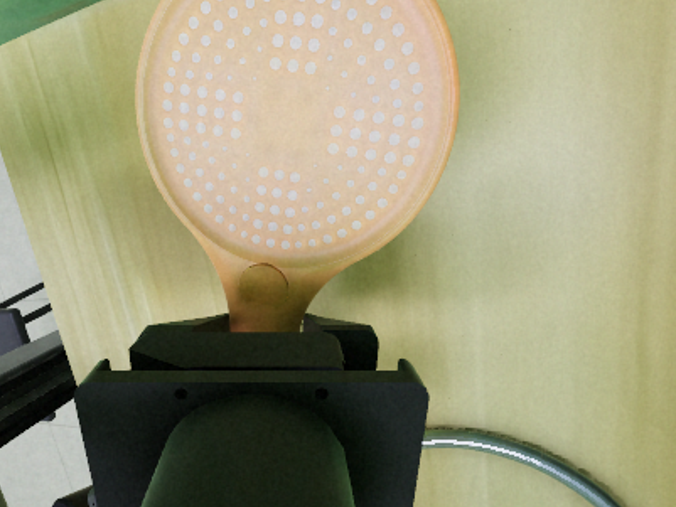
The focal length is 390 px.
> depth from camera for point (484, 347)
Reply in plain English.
That's 32.2 cm.
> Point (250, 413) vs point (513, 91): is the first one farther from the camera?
no
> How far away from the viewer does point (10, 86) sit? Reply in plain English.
36.0 cm from the camera.
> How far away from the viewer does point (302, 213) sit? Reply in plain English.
Roughly 17.0 cm.
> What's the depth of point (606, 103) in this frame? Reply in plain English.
Estimated at 27.3 cm.
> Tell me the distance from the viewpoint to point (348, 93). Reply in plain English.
Around 15.5 cm.
